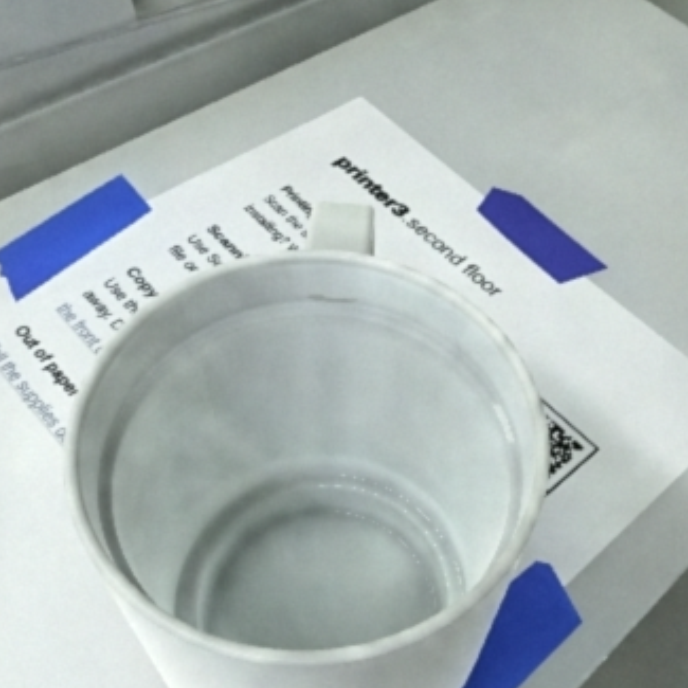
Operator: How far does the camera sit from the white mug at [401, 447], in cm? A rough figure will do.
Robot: Maybe 23 cm.
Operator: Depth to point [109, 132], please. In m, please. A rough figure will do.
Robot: It's about 0.39 m away.
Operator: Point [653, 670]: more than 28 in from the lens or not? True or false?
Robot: False.
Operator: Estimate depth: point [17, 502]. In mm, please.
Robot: Depth: 277 mm.
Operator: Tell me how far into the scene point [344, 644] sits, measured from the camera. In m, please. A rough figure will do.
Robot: Maybe 0.23 m.
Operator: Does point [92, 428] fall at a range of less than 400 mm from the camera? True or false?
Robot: True.
